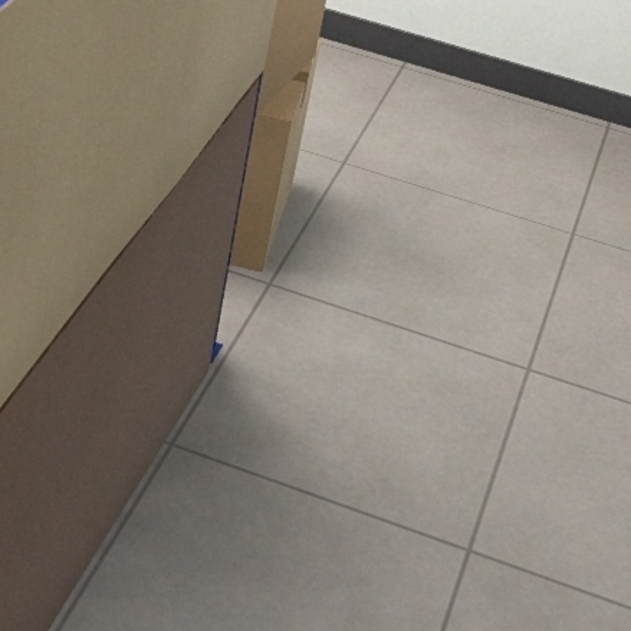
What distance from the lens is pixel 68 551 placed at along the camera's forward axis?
7.914 ft

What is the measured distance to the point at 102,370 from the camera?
89.07 inches

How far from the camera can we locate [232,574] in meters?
2.629

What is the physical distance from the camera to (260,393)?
9.970 ft

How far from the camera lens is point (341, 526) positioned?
277.5cm

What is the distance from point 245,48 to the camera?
2.497 meters

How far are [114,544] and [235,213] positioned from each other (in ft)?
2.179

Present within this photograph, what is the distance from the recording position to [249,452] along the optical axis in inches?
113.84

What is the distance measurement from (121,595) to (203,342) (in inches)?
23.03

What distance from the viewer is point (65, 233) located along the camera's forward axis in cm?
188.9

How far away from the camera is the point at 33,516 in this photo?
84.49 inches

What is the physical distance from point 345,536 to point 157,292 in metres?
0.634

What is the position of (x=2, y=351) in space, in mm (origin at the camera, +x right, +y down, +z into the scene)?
(-384, 44, 1797)

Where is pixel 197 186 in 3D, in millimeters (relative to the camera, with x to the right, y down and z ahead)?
(-197, -215, 2471)

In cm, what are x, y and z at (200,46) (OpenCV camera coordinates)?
(-17.0, -39.6, 219.1)
